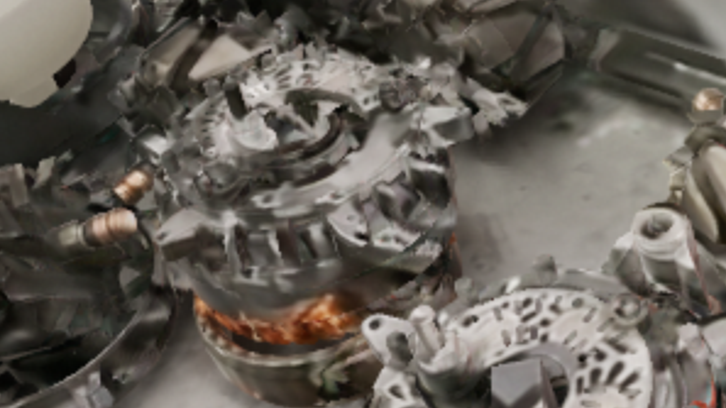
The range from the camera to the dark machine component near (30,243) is 652 millimeters.
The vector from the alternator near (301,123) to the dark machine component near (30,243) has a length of 133 millimeters.
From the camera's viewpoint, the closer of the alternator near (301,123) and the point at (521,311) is the point at (521,311).
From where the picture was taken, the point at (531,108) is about 724 millimeters away.
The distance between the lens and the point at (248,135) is 582 millimeters.
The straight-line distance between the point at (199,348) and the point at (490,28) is 204 millimeters.
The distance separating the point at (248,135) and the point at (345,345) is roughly 99 millimeters.
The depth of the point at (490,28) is 660 millimeters.
